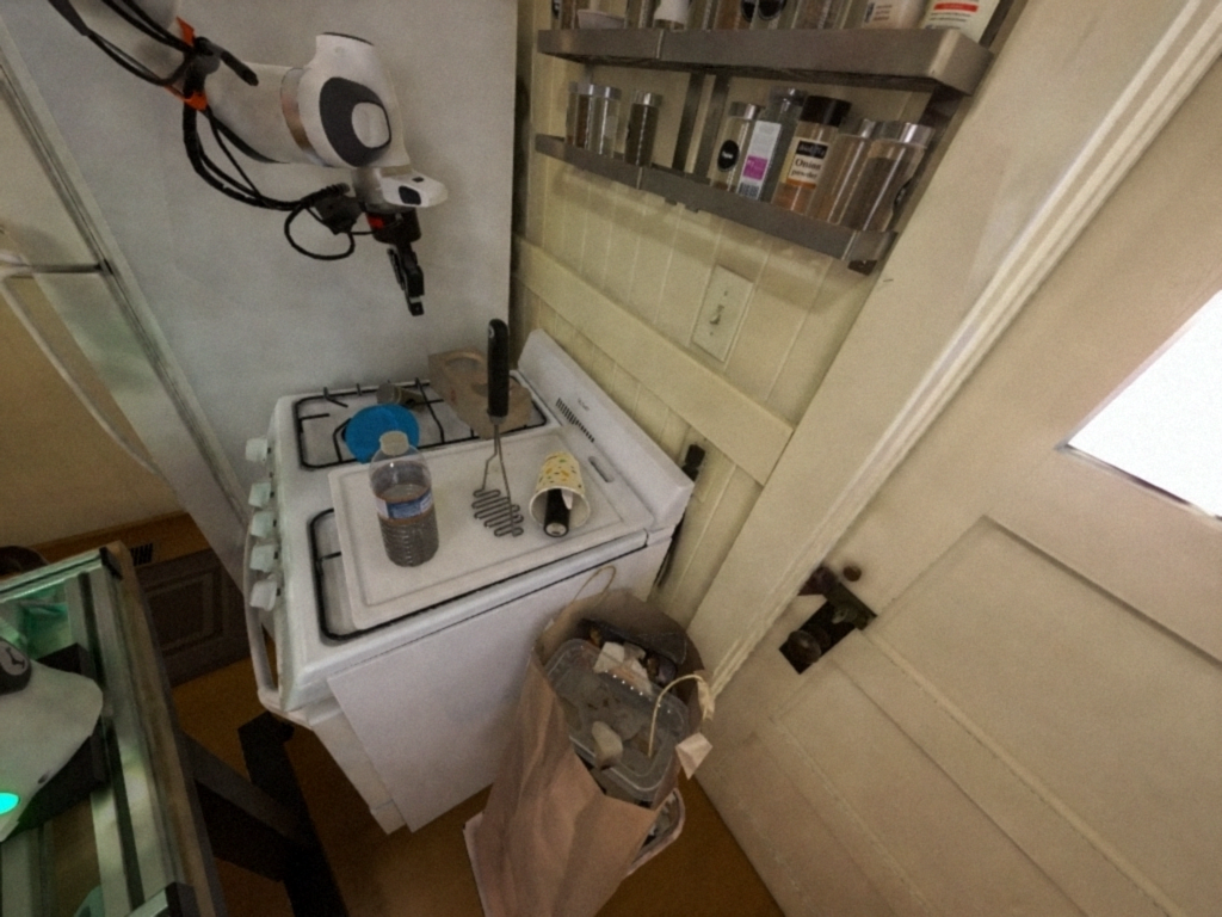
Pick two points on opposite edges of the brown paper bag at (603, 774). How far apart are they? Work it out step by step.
Actual size ≈ 24.2 cm
Edge pixels: (515, 715), (658, 811)
Apparent size = sqrt((658 - 515)^2 + (811 - 715)^2) = 172 px
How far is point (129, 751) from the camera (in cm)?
42.8
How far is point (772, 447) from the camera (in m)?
0.570
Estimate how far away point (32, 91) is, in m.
0.518
